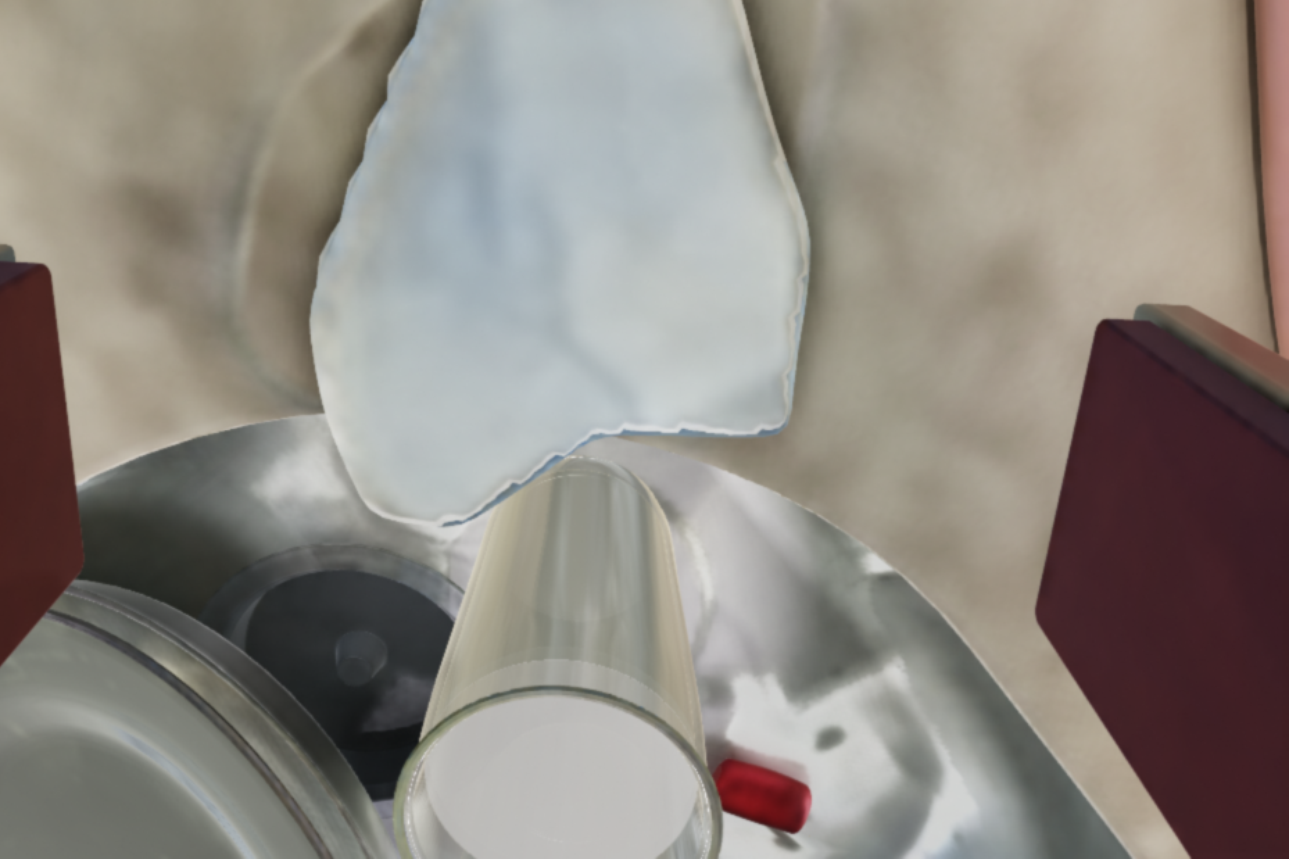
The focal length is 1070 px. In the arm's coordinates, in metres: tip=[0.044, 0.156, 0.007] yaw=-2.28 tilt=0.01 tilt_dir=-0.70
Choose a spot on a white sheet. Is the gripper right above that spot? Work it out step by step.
White sheet: at (565, 107)
Going straight down, the gripper lands at: (578, 274)
Error right in the image ≈ -0.002 m
Error up in the image ≈ 0.018 m
Image right, in the arm's axes = (cos(yaw), sin(yaw)) = (cos(-2.28), sin(-2.28)) = (-0.651, -0.759)
Image up, in the arm's axes = (-sin(yaw), cos(yaw)) = (0.759, -0.651)
Move = error right × image right + error up × image up = -0.002 × (-0.651, -0.759) + 0.018 × (0.759, -0.651) = (0.015, -0.010) m
Target = tip + move = (0.044, 0.156) + (0.015, -0.010) = (0.059, 0.146) m
Length of the move = √(0.015² + (-0.010)²) = 0.018 m
Lined up (within 0.02 m)? 0.018 < 0.02, so yes
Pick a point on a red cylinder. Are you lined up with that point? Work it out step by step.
Red cylinder: at (745, 797)
Going straight down, the gripper lands at: (578, 274)
Error right in the image ≈ 0.064 m
Error up in the image ≈ -0.226 m
Image right, in the arm's axes = (cos(yaw), sin(yaw)) = (cos(-2.28), sin(-2.28)) = (-0.651, -0.759)
Image up, in the arm's axes = (-sin(yaw), cos(yaw)) = (0.759, -0.651)
Move = error right × image right + error up × image up = 0.064 × (-0.651, -0.759) + (-0.226) × (0.759, -0.651) = (-0.213, 0.099) m
Target = tip + move = (0.044, 0.156) + (-0.213, 0.099) = (-0.169, 0.255) m
Length of the move = √((-0.213)² + 0.099²) = 0.235 m
Lined up (within 0.02 m)? 0.235 ≥ 0.02, so no
